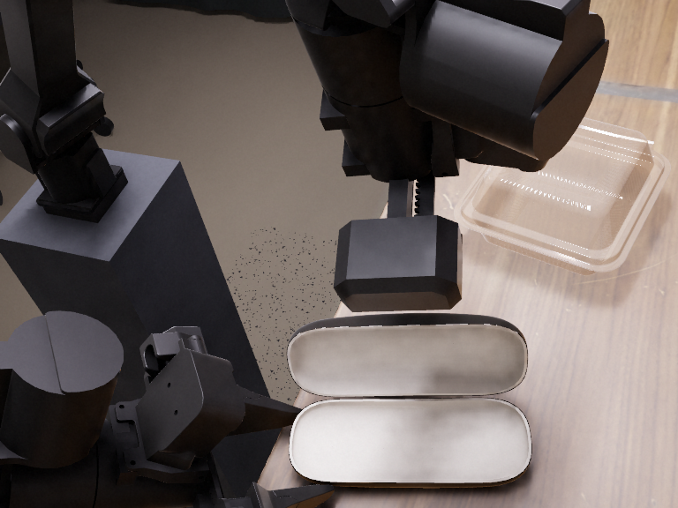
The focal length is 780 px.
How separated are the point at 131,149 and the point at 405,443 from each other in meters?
1.860

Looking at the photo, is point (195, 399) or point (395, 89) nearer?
point (395, 89)

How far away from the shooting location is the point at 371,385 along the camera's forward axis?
563 millimetres

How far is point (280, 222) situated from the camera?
195.7cm

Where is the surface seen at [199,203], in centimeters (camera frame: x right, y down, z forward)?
(-36.6, -13.3, 204.7)

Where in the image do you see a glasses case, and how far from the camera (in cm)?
(351, 444), 54.9 cm

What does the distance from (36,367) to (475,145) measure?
24.1cm

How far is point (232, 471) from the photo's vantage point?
3.465 ft

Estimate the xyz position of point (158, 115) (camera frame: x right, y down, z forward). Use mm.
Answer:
(-537, -411, 2328)

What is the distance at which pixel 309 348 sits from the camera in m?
0.557

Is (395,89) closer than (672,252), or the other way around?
(395,89)

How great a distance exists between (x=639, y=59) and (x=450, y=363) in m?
0.435

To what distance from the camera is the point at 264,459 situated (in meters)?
1.157

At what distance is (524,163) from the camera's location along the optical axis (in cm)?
39.2

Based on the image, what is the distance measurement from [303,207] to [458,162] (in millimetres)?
1594

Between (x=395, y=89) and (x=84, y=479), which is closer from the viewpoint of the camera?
(x=395, y=89)

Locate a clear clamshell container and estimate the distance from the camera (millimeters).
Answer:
[616,165], 598 millimeters

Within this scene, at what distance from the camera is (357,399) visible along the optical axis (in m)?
0.559

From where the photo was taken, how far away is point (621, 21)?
0.850 metres
